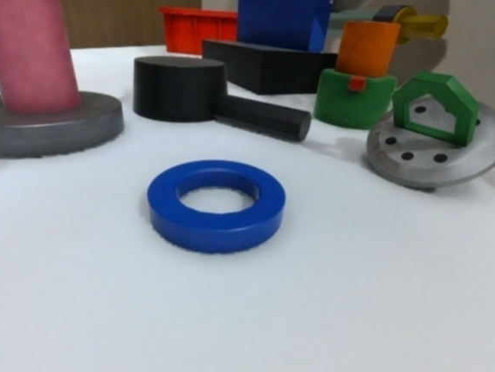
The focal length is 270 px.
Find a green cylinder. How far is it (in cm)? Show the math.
Pixel: (370, 99)
Endpoints: (351, 128), (357, 75)
Apparent span = √((357 - 351)² + (128 - 75)²) = 53 px
Physical span ≈ 2.9 cm
Distance = focal length · physical span / apparent span = 270 · 2.9 / 53 = 14.8 cm
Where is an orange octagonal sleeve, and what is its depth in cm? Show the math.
Pixel: (370, 56)
Endpoints: (340, 42), (391, 53)
Apparent span = √((391 - 340)² + (53 - 42)²) = 52 px
Physical span ≈ 2.8 cm
Distance = focal length · physical span / apparent span = 270 · 2.8 / 52 = 14.5 cm
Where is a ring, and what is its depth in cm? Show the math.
Pixel: (182, 232)
Endpoints: (148, 207), (284, 207)
Apparent span = 284 - 148 = 136 px
Physical span ≈ 3.4 cm
Distance = focal length · physical span / apparent span = 270 · 3.4 / 136 = 6.8 cm
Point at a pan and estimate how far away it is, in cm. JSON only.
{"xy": [183, 86], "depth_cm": 14.1}
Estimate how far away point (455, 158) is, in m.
0.093
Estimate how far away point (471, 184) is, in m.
0.106
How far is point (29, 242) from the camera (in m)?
0.063
